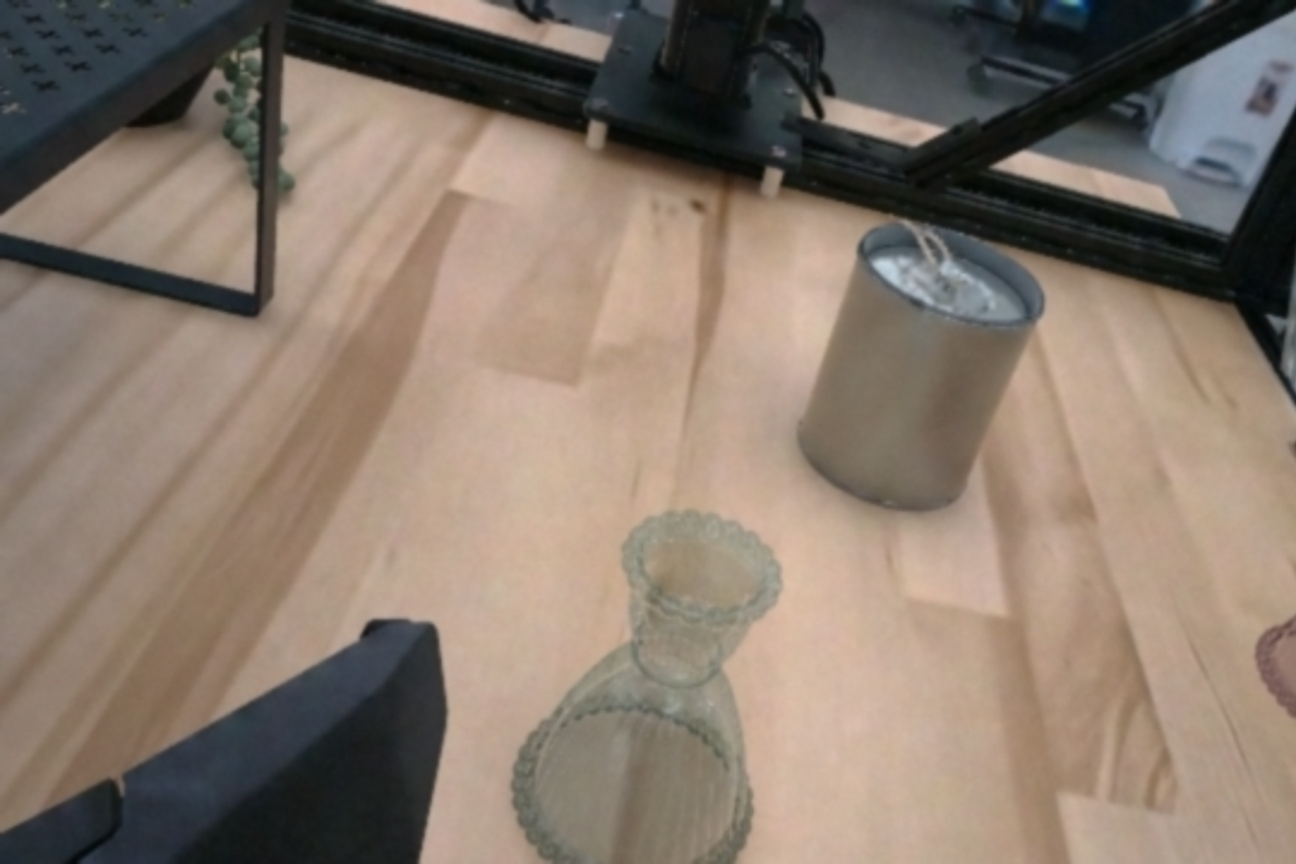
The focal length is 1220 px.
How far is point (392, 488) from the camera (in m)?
0.429
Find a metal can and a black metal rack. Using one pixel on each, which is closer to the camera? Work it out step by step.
Metal can: pixel (906, 421), depth: about 47.2 cm
Black metal rack: pixel (106, 78), depth: about 32.0 cm
Comparison: 32.0 < 47.2
Closer to the camera: black metal rack
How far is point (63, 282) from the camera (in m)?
0.477
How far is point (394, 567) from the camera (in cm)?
39.8
